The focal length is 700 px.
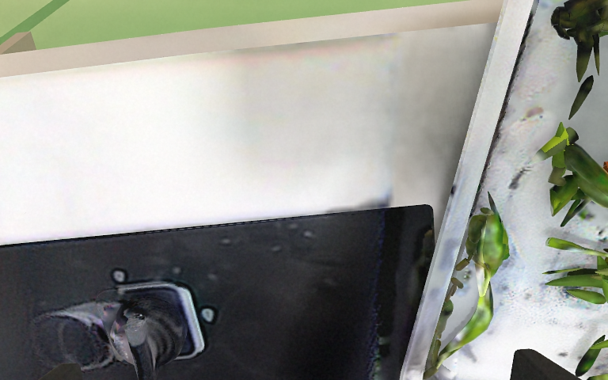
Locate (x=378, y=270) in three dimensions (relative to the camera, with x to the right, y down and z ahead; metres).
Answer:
(0.037, 0.040, 0.349)

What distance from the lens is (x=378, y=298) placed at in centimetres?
35.7

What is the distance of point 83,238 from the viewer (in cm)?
34.6

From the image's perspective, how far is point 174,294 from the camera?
35.8cm

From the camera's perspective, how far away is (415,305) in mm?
358

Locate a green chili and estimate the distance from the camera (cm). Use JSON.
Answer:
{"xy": [490, 242], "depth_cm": 31.7}

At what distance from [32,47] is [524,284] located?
0.428m

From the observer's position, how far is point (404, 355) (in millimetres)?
375

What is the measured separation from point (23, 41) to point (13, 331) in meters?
0.267

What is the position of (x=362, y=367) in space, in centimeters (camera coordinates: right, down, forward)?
(3.2, 9.7, 38.1)

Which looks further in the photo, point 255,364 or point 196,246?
point 255,364

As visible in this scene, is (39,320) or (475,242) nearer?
(475,242)

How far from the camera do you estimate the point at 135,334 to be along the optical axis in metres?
0.338

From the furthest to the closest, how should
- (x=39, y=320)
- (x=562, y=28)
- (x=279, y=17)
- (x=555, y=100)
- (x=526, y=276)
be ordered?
(x=279, y=17), (x=39, y=320), (x=526, y=276), (x=555, y=100), (x=562, y=28)

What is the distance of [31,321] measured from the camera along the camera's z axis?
1.225ft

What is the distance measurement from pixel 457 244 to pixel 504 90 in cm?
7.3

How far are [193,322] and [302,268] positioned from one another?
0.067 m

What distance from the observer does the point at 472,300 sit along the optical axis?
35.4 centimetres
